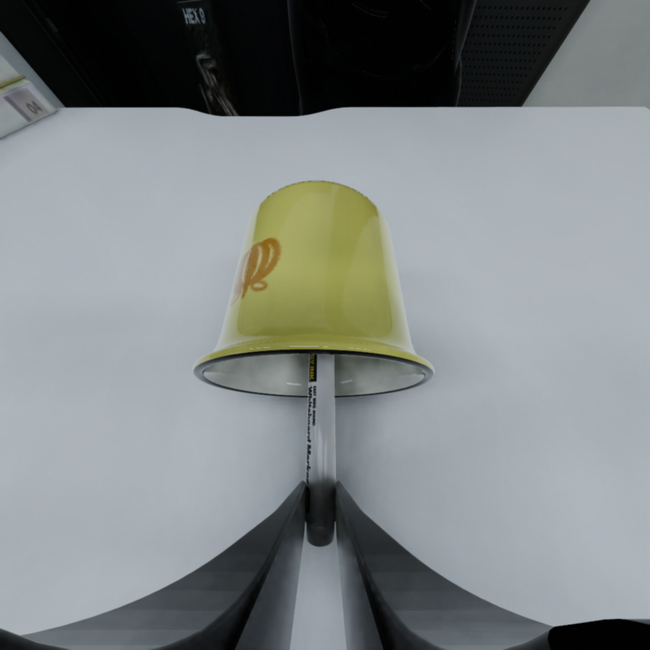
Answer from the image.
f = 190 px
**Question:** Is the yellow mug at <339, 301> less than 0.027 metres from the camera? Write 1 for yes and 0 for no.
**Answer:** 0

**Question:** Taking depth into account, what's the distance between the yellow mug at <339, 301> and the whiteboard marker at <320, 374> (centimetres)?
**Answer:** Just about 5.8 centimetres.

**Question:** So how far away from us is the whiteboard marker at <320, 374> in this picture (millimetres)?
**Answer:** I'd say 106 millimetres.

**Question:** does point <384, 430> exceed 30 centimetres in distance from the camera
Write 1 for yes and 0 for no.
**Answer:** 0

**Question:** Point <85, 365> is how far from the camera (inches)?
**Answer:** About 5.6 inches from the camera.

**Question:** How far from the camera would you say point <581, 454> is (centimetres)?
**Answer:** The depth is 11.9 centimetres.

